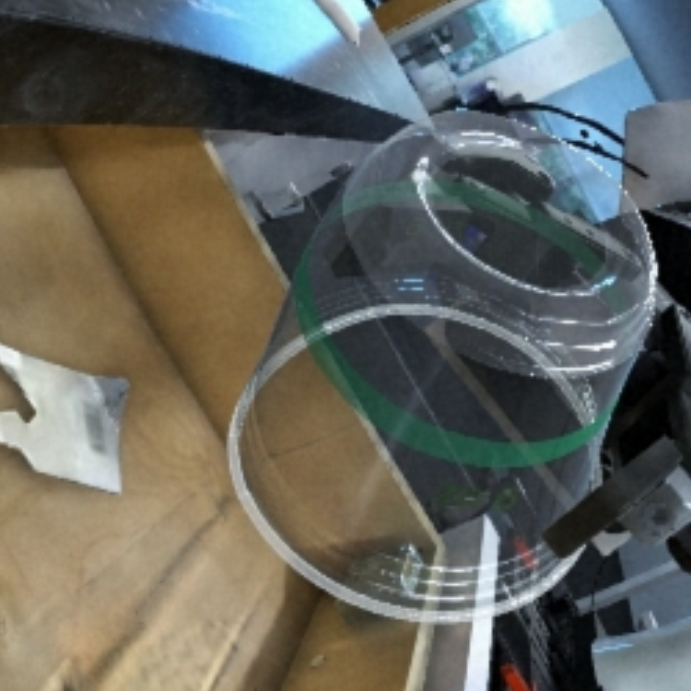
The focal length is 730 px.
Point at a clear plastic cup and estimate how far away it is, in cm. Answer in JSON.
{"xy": [507, 297], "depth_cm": 10.7}
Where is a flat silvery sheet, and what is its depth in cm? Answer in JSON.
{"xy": [67, 451], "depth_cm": 27.6}
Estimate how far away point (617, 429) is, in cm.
19.6
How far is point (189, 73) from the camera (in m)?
0.20
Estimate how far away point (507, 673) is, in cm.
50.0
